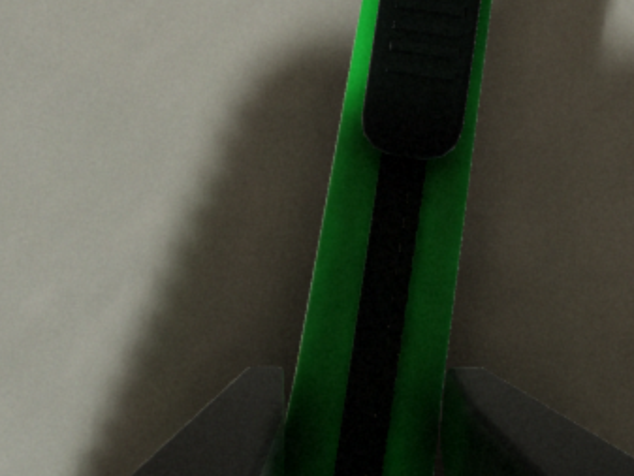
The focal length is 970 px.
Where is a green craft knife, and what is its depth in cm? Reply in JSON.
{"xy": [373, 301], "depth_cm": 11.6}
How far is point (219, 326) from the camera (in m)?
0.15
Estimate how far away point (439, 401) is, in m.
0.11
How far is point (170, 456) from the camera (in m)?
0.08
